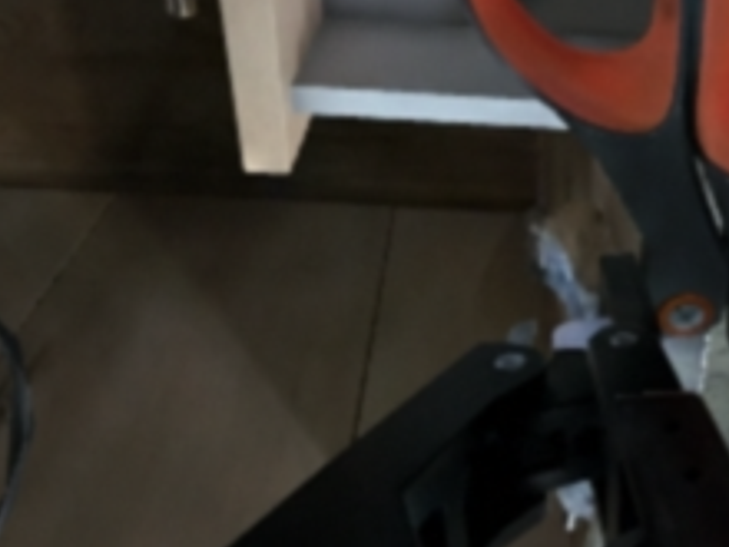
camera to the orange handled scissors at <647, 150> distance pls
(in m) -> 0.13 metres
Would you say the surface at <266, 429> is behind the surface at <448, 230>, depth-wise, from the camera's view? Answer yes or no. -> no
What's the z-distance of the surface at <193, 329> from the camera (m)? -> 1.01 metres
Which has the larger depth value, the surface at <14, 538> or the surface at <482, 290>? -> the surface at <482, 290>
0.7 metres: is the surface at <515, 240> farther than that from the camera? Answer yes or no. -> yes
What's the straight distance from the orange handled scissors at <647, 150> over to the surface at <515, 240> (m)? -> 1.01 metres
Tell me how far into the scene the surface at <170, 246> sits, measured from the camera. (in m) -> 1.14 metres
